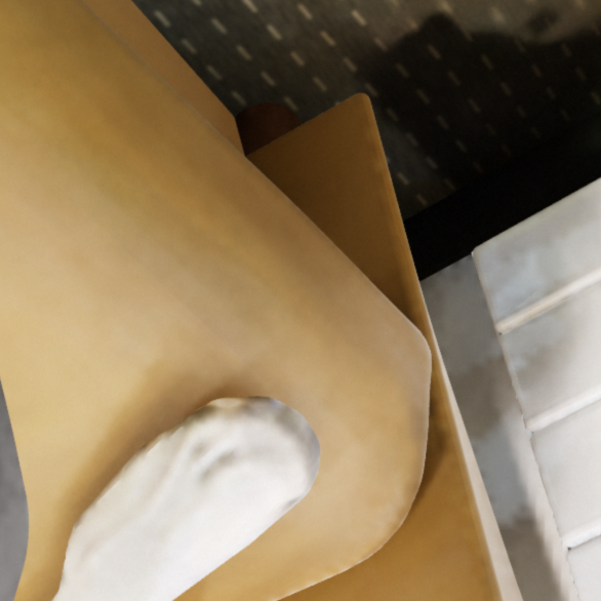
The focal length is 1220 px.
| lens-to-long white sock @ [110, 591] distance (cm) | 42.8 |
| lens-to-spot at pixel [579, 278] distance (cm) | 70.5 |
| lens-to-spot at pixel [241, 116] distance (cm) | 84.5 |
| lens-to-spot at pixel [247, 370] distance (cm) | 44.4 |
